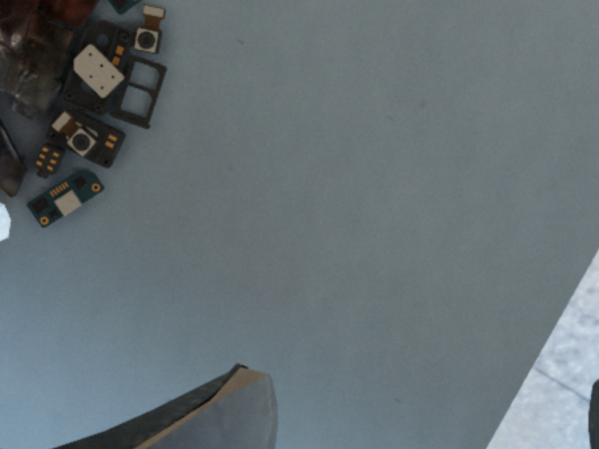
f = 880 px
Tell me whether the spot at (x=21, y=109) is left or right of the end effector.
Left
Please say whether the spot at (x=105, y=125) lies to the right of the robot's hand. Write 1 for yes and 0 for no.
0
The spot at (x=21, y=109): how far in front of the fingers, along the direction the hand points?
20.8 cm
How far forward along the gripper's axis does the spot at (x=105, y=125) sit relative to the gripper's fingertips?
20.5 cm
